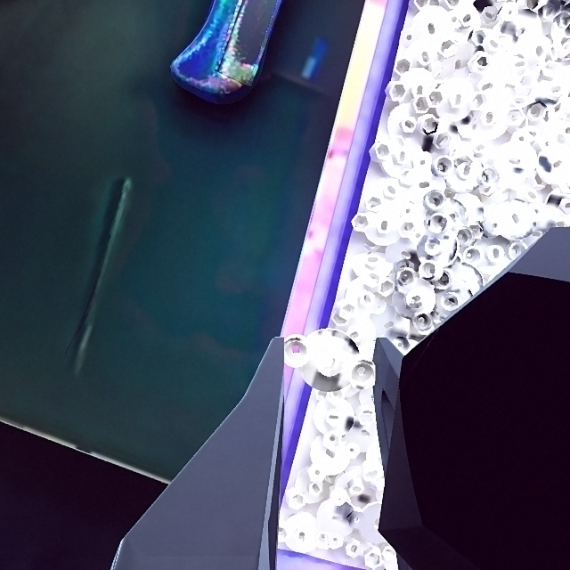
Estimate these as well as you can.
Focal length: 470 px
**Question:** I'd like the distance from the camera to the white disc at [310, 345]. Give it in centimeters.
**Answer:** 13.8 centimeters

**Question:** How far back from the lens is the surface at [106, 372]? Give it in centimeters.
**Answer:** 23.9 centimeters

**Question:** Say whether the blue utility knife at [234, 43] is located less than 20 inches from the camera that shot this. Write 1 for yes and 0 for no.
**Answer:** 1

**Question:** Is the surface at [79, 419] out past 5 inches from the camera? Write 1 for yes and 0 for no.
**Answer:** 1

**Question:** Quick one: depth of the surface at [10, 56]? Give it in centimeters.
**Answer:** 23.2 centimeters

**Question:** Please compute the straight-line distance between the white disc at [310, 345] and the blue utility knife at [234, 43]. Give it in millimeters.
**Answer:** 154 millimeters

